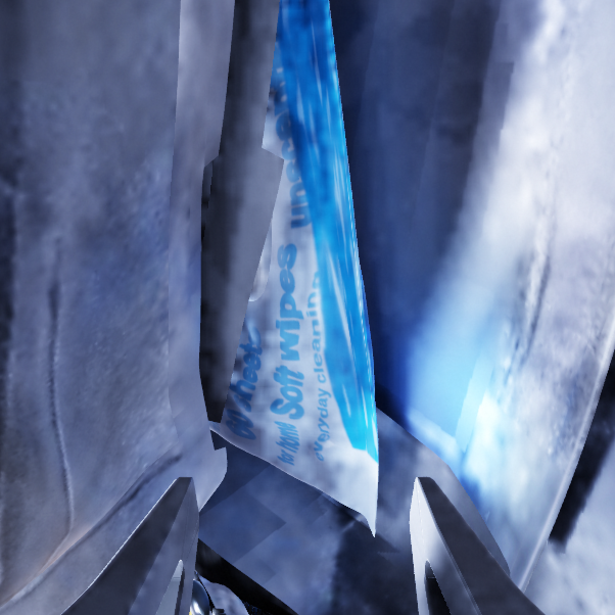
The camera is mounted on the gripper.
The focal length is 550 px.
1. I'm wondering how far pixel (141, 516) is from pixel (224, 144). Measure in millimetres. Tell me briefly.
About 97 mm apart.
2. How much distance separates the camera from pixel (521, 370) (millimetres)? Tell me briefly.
151 mm or so.
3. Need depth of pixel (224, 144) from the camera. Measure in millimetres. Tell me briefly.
136 mm.
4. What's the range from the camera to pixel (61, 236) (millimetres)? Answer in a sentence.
The depth is 81 mm.
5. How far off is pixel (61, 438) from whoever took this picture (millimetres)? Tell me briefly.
102 mm or so.
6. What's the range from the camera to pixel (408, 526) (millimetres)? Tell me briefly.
About 218 mm from the camera.
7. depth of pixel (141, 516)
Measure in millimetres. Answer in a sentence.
That's 143 mm.
